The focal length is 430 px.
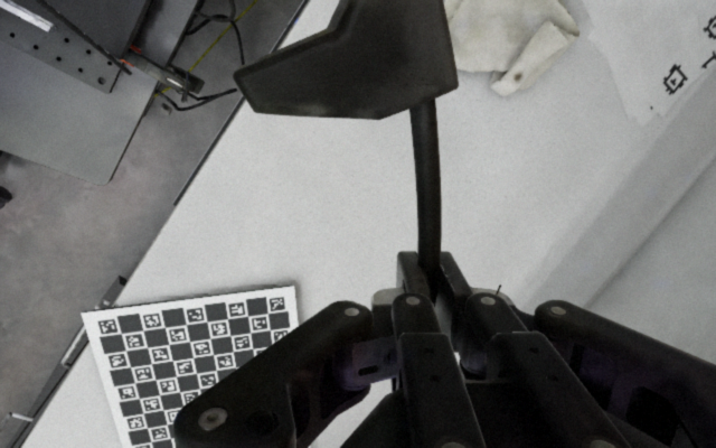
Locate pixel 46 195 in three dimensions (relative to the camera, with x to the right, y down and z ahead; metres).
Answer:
(-0.953, -0.087, 1.330)

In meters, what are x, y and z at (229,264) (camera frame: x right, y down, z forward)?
(-0.192, 0.061, 0.650)

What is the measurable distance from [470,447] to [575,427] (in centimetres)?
2.0

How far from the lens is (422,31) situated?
0.120 m

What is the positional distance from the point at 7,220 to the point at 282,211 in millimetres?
1175

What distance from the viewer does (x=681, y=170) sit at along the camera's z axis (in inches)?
28.25

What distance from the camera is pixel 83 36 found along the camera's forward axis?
0.453m

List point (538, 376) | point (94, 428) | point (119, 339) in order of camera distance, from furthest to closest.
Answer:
point (94, 428) > point (119, 339) > point (538, 376)

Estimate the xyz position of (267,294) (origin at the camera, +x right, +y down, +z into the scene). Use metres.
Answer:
(-0.136, 0.106, 0.657)

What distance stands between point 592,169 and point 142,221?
4.287 ft

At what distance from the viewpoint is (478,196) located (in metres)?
0.724

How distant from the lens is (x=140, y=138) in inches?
52.92

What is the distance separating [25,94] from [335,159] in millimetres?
404

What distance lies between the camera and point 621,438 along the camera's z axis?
2.95 inches

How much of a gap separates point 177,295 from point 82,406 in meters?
0.233

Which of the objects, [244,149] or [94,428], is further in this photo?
[94,428]

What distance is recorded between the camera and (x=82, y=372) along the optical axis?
64.7cm

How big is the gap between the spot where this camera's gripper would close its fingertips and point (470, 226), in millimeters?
592

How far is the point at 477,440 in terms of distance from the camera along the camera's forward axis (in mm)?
74

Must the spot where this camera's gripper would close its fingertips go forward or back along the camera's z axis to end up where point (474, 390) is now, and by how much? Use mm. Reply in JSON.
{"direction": "back", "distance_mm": 77}

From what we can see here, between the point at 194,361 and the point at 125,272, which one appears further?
the point at 125,272

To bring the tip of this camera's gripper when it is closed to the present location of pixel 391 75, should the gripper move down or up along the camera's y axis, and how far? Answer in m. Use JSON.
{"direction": "up", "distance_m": 0.061}

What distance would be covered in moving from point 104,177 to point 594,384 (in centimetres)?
65.2

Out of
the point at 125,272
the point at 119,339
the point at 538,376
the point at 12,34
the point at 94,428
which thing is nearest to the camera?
the point at 538,376

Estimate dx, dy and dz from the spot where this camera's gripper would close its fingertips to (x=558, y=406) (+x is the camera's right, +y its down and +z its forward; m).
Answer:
(0.012, 0.015, -0.091)

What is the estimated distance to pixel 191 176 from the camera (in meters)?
0.652

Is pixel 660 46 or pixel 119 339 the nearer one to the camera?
pixel 119 339
